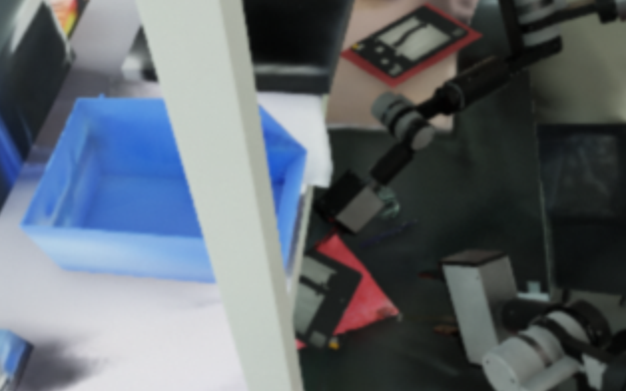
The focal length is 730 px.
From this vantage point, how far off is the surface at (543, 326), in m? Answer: 0.730 m.
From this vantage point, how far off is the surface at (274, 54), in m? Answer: 1.084 m.
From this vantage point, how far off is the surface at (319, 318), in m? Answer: 1.298 m.
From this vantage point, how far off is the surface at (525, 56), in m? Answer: 1.426 m.
